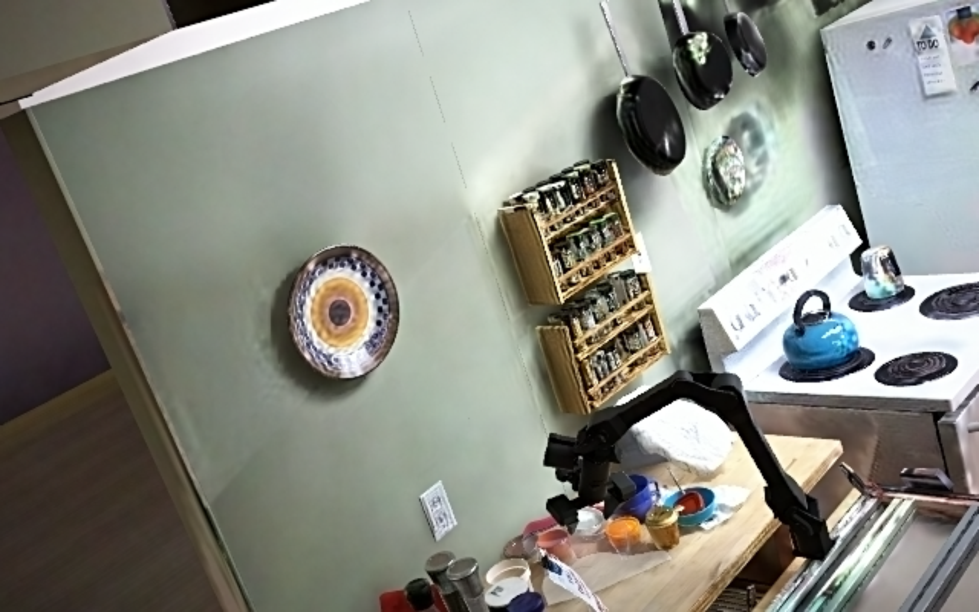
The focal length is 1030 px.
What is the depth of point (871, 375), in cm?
260.5
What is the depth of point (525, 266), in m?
2.39
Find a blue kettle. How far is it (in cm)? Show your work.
Pixel: (823, 352)
Edges: (787, 362), (839, 313)
Size in the image = √((839 - 787)² + (362 - 313)²) = 71 px
Physical size ≈ 18.6 cm
Depth = focal length · physical size / size in the image = 1030 · 18.6 / 71 = 269.8 cm
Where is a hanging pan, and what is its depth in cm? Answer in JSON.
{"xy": [710, 87], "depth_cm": 267.4}
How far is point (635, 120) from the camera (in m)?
2.52
